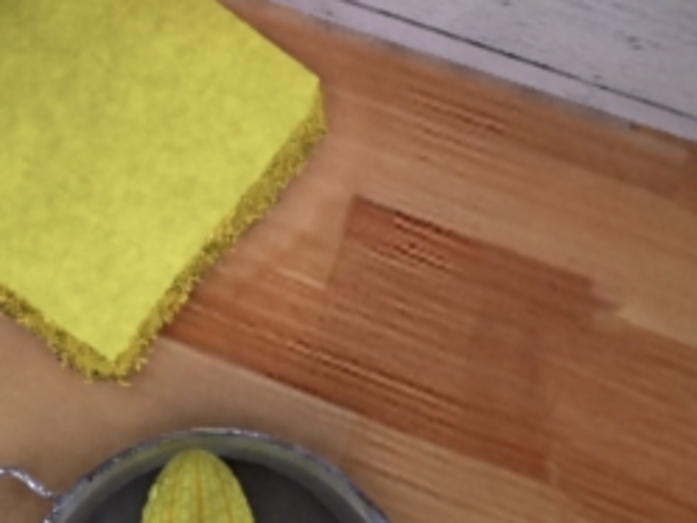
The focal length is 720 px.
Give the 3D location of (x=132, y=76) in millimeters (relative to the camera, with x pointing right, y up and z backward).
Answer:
(-67, 56, -208)

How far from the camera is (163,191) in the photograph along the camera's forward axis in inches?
7.98

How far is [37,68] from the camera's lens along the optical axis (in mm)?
202

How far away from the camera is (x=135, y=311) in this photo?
0.638 ft

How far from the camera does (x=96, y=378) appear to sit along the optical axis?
191 millimetres

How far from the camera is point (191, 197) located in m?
0.204

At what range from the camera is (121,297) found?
194mm

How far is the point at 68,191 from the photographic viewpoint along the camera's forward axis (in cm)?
19.7

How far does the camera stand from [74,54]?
20.5 cm

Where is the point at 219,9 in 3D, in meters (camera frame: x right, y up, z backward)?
(-0.042, 0.078, -0.220)

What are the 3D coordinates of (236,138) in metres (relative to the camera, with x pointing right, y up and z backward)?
(-0.036, 0.036, -0.211)

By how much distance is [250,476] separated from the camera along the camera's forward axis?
197mm
